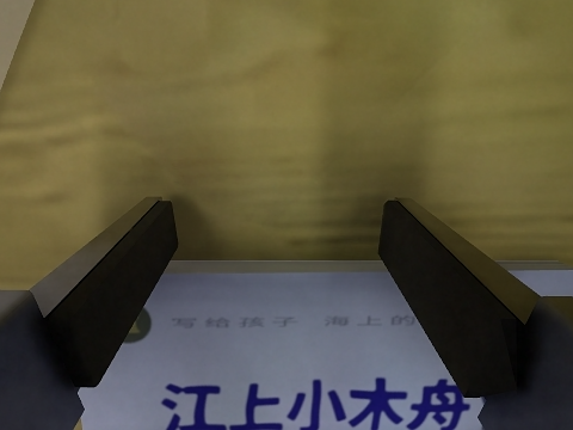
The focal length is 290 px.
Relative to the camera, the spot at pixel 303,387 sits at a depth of 3.4 in.
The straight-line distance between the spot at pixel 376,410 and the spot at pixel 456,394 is 1.0 in.
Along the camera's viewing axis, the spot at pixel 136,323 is 3.1 in out.
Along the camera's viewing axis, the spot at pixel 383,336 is 3.3 in out.
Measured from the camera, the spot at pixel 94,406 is 3.2 in away.
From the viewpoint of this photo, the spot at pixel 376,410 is 3.5 in away.
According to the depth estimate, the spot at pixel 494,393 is 1.6 in from the camera.
